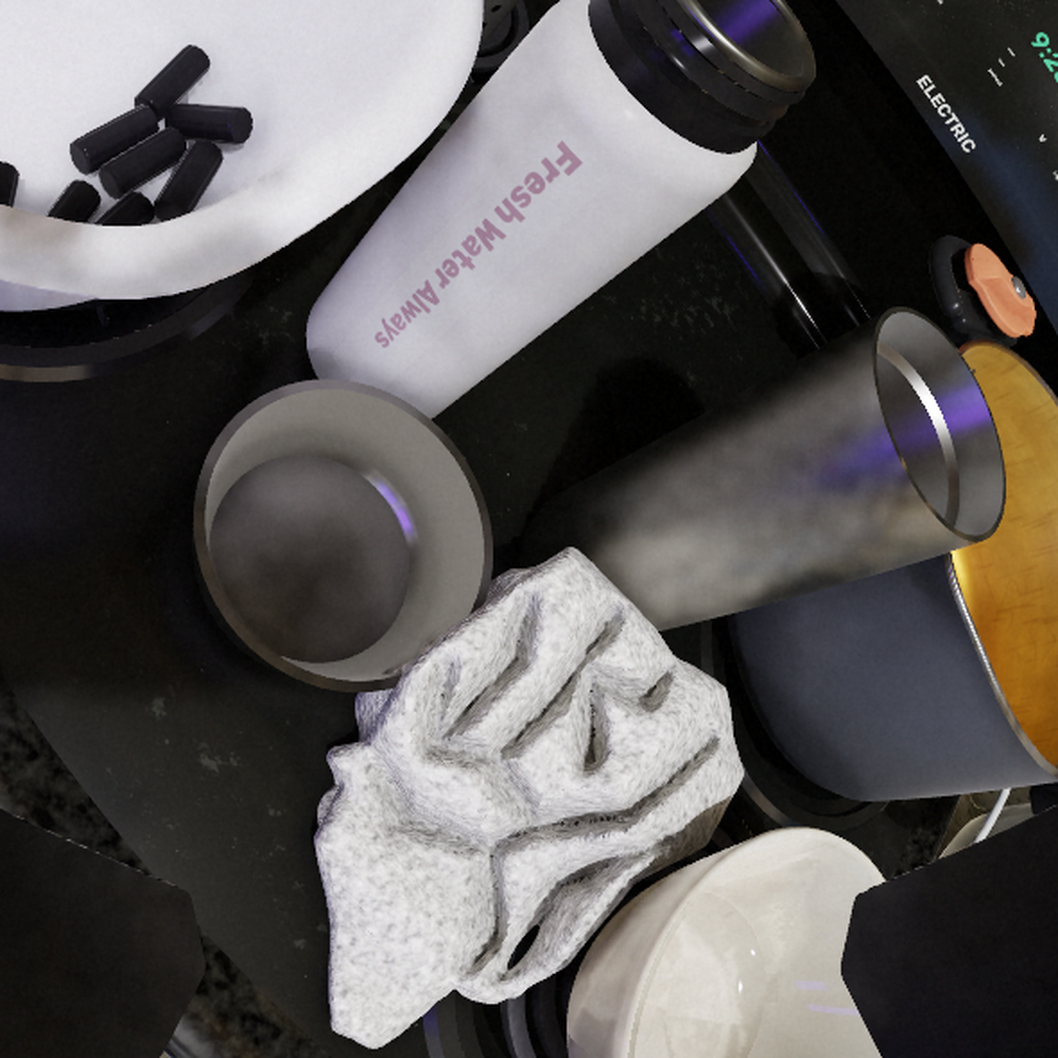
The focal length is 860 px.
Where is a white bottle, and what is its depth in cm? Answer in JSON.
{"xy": [569, 135], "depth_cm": 21.1}
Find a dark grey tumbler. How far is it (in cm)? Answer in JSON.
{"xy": [800, 450], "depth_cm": 24.2}
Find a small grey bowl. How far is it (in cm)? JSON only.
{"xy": [363, 572], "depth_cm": 32.4}
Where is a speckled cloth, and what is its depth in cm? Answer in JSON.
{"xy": [537, 807], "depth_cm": 28.4}
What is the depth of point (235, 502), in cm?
30.6
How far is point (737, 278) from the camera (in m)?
0.542
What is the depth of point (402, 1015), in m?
0.256
